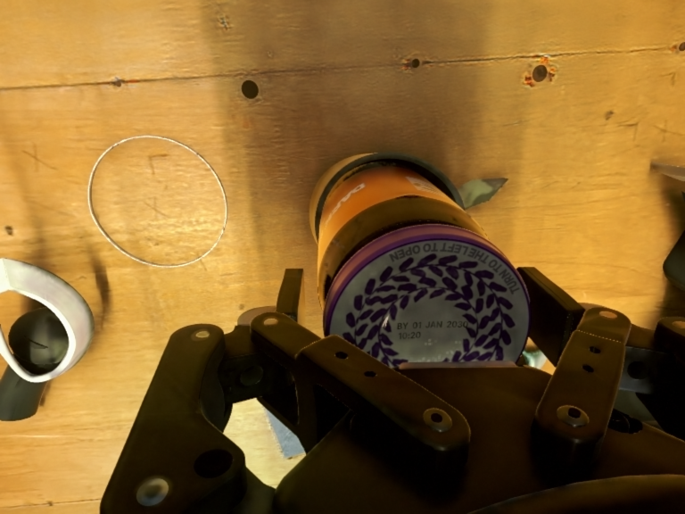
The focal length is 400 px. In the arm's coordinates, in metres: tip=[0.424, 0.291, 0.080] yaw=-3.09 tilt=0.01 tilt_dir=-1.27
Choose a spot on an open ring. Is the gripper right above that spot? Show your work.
Open ring: at (476, 194)
Spot straight below the gripper: (379, 223)
Gap right in the picture ≈ 0.054 m
Gap up in the picture ≈ 0.019 m
Picture right, in the arm's axes = (cos(yaw), sin(yaw)) = (cos(-3.09), sin(-3.09)) = (-0.999, -0.052)
Picture up, in the arm's axes = (-sin(yaw), cos(yaw)) = (0.052, -0.999)
Move = gap right × picture right + gap up × picture up = 0.054 × (-0.999, -0.052) + 0.019 × (0.052, -0.999) = (-0.053, -0.022) m
Goal = tip + move = (0.424, 0.291) + (-0.053, -0.022) = (0.371, 0.269) m
Length of the move = √((-0.053)² + (-0.022)²) = 0.057 m
Lined up (within 0.02 m)? 0.057 ≥ 0.02, so no
